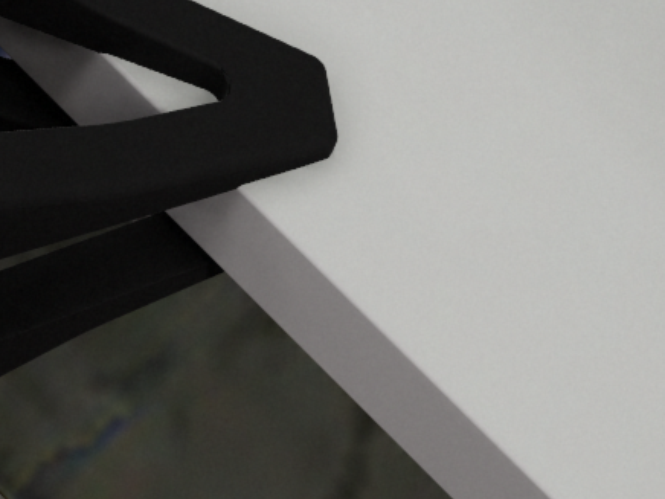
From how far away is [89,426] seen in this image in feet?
1.686

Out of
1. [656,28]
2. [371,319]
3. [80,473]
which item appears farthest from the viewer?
[80,473]

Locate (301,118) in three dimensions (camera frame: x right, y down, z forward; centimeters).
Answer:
(-0.4, -1.7, 38.5)

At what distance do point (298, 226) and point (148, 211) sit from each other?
0.020m

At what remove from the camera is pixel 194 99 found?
0.387 meters

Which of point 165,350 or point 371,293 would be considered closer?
point 371,293

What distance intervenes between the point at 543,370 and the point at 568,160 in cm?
3.5

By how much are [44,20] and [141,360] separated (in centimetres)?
14.1

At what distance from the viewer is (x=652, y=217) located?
39.9 centimetres

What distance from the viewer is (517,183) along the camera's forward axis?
15.57 inches

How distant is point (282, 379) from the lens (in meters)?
0.516

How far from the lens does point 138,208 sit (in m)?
0.372

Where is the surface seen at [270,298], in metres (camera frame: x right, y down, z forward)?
(-0.008, 0.006, 0.388)

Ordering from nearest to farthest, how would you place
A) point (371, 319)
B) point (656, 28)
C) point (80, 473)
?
1. point (371, 319)
2. point (656, 28)
3. point (80, 473)

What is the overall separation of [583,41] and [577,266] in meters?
0.039

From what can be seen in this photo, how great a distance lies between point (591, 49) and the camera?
0.413 m

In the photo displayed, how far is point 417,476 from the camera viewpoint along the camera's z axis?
511mm

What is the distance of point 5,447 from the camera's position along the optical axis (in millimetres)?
513

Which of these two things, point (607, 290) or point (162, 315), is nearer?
point (607, 290)

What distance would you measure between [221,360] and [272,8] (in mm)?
128

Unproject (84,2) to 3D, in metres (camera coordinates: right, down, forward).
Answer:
(-0.032, -0.032, 0.381)

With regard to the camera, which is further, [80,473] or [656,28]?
[80,473]

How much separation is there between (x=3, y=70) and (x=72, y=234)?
0.150ft
